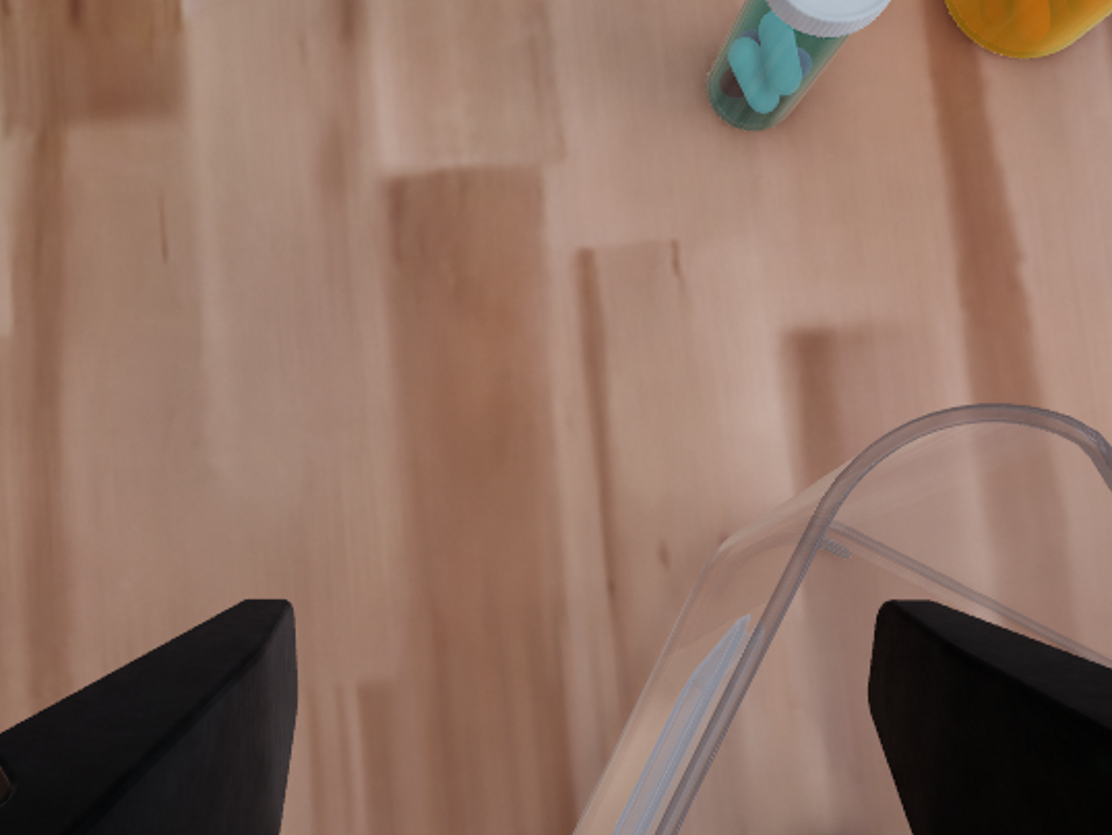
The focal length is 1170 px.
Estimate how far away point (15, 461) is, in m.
0.270
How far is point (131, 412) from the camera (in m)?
0.272
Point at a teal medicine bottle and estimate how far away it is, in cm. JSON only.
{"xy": [774, 73], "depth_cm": 24.6}
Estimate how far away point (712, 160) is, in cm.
27.9
